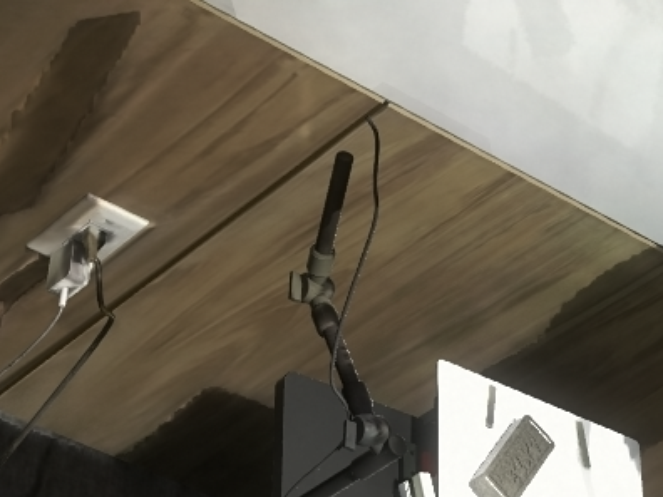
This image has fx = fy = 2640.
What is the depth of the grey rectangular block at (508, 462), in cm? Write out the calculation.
True size ~ 5.6 cm
Opposite edges: (491, 450), (532, 479)
Apparent size = sqrt((532 - 491)**2 + (479 - 450)**2) = 50 px
Depth = focal length * true size / apparent size = 2640 * 5.6 / 50 = 295.7 cm
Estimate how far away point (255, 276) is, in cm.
322.7
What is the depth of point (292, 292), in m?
2.664
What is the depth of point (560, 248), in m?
3.154
